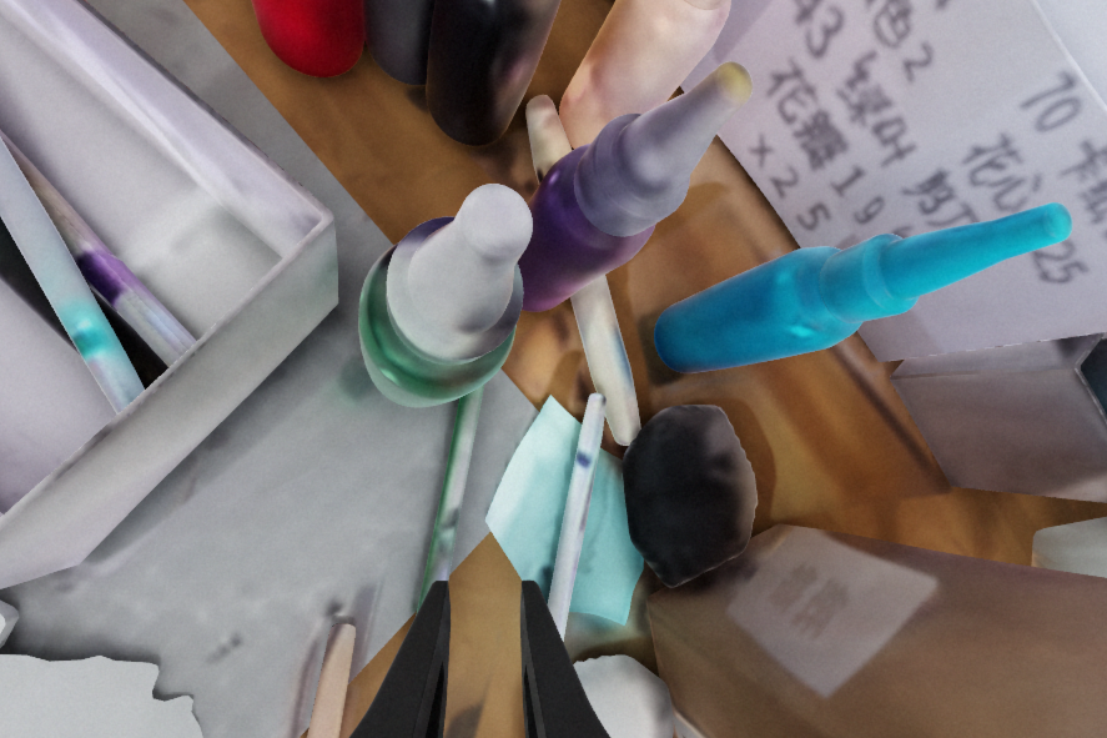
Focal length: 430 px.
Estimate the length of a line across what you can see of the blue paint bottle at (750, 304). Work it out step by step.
Physical size ≈ 3.1 cm
Opposite edges: (741, 272), (766, 361)
Size in pixels = sqrt((766 - 741)^2 + (361 - 272)^2) = 92 px
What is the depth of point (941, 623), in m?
0.11
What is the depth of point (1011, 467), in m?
0.20
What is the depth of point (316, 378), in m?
0.15
